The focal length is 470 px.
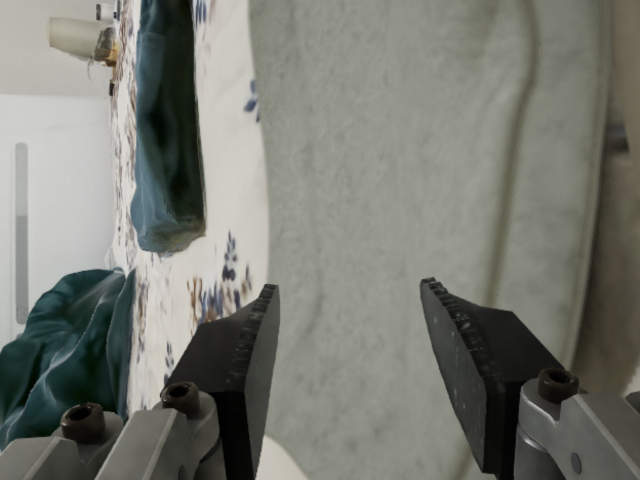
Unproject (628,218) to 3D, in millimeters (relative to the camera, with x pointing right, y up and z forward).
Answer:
(102, 7, 155)

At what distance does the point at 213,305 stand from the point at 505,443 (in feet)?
1.367

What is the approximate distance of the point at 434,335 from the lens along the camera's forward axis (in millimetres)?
113

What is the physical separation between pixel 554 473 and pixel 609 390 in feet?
0.357

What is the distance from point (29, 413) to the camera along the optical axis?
117.8cm

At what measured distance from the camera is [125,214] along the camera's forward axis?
1411mm

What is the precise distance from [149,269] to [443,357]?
2.875 ft

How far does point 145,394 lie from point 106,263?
1065 mm

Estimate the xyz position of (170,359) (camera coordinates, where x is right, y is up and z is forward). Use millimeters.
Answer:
(-217, -174, 680)

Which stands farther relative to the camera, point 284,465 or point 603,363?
point 284,465

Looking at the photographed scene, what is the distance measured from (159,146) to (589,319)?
1.488 feet

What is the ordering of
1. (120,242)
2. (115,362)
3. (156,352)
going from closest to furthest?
(156,352)
(115,362)
(120,242)

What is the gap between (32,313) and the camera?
1.598 metres

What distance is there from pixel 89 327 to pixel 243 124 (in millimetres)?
1029

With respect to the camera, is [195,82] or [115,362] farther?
[115,362]

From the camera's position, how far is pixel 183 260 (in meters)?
0.588

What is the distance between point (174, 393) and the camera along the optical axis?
0.071 m

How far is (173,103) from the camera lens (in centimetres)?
52.1

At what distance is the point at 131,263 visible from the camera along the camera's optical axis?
1.320 meters

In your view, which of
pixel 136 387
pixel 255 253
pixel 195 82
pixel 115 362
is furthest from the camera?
pixel 115 362

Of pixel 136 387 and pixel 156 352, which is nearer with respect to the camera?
pixel 156 352

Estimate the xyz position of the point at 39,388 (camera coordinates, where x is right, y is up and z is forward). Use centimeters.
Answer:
(-73.2, -38.6, 122.0)

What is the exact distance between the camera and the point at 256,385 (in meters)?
0.088
